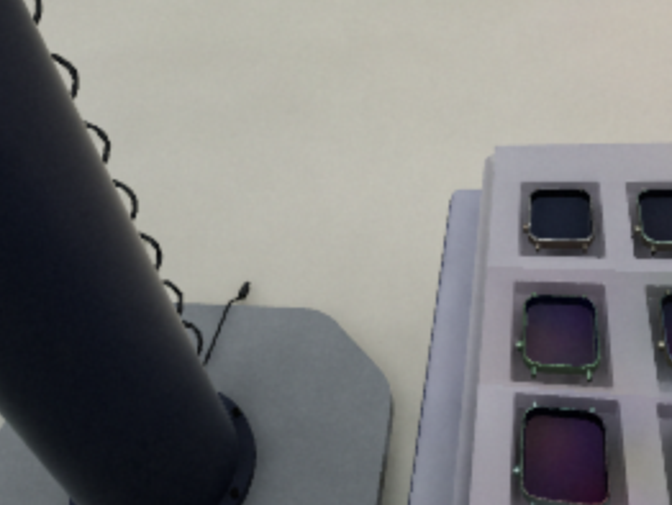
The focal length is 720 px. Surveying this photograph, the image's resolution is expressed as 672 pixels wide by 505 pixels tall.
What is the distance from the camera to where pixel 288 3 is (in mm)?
1732

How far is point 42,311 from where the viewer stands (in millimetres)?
538

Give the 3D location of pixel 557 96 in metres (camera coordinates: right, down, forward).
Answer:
(0.394, -0.281, 1.262)

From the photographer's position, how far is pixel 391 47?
1490 millimetres

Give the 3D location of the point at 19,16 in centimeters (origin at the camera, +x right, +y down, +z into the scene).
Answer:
(-20.8, -15.6, 46.1)

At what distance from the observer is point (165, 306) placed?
0.662 m

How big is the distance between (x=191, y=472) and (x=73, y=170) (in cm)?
35.5

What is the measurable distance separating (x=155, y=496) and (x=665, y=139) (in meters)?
0.905

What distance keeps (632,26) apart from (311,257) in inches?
32.01

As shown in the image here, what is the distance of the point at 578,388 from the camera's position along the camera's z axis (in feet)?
1.165

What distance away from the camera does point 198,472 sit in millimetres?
747

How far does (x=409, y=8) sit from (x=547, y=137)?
0.578 m

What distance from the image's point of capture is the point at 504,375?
0.368 meters

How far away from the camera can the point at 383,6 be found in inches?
64.17

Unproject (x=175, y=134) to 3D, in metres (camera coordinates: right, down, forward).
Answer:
(-0.314, -0.236, 1.401)

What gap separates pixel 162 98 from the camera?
151.1 cm

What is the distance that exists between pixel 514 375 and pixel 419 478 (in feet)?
0.247
